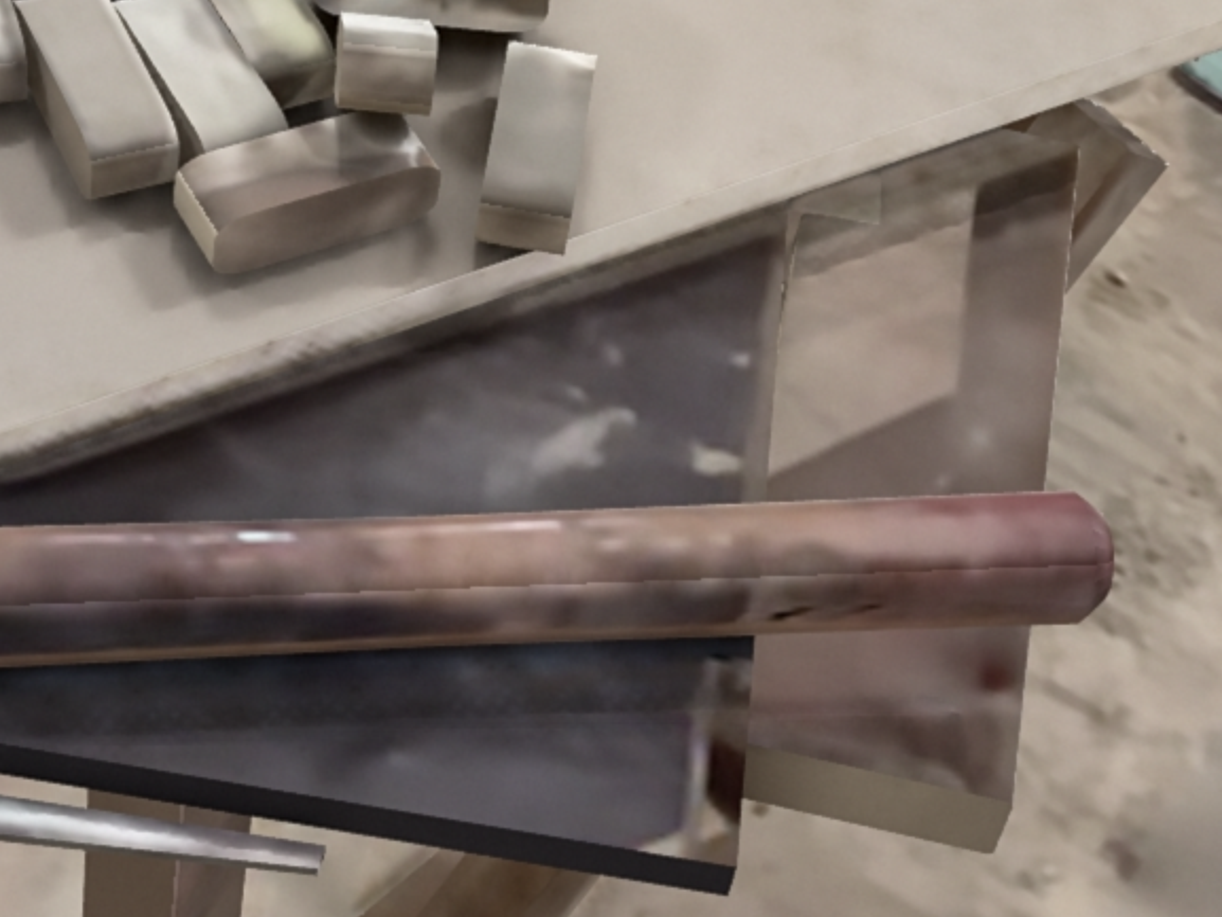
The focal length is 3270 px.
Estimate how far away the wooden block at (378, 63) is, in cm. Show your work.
Physical size: about 2.4 cm
Edge pixels: (337, 59), (436, 69)
Size in pixels = sqrt((436 - 337)^2 + (69 - 59)^2) = 100 px
Depth = focal length * physical size / size in pixels = 3270 * 2.4 / 100 = 78.5 cm
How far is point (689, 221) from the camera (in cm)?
85.2
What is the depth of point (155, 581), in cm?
72.4
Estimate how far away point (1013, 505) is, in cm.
76.5
